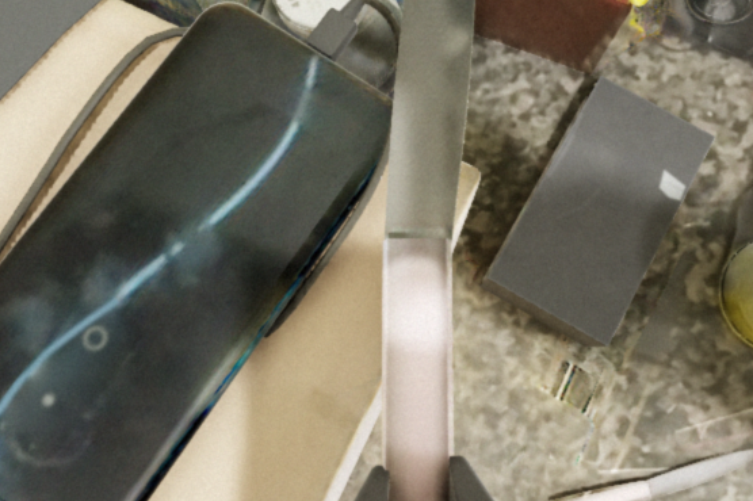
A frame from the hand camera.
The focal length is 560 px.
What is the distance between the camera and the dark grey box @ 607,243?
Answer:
Maybe 422 mm.
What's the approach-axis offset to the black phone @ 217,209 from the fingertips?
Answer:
Estimated 67 mm.
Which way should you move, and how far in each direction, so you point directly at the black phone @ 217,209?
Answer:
54 mm left and 35 mm up.
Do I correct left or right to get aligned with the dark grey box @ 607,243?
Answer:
I'd say right.
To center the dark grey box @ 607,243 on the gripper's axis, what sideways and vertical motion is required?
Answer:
The gripper should go 145 mm right and 73 mm down.
